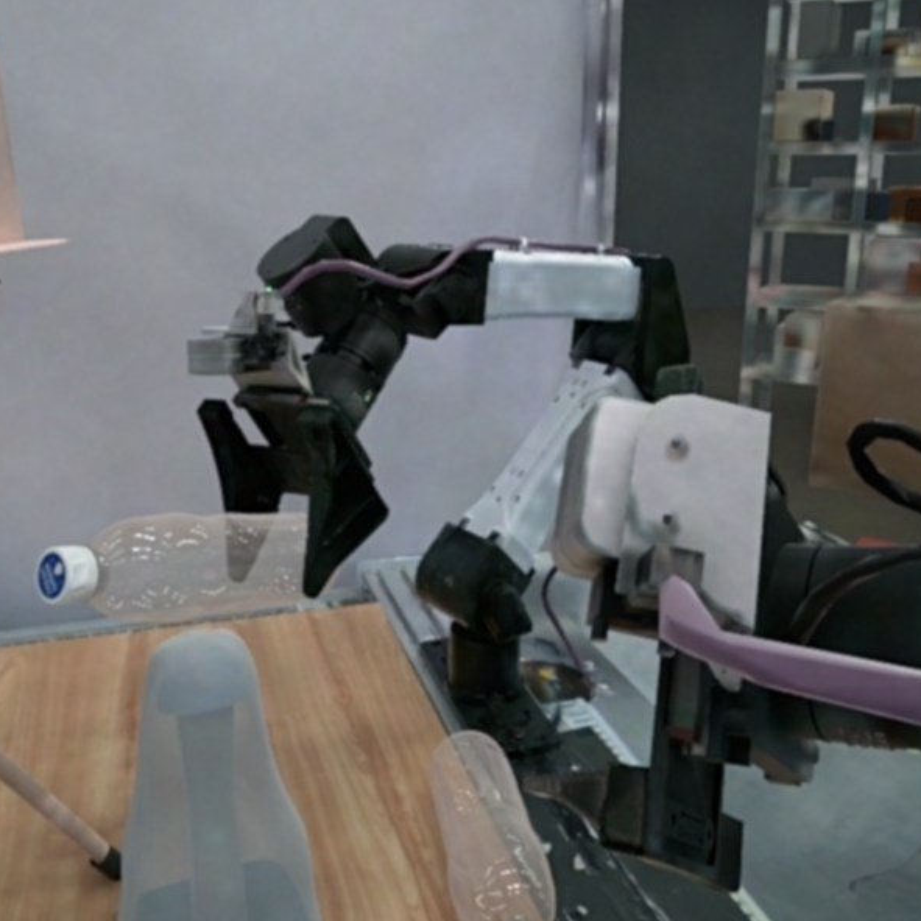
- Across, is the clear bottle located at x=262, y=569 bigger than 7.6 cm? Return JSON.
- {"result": false}
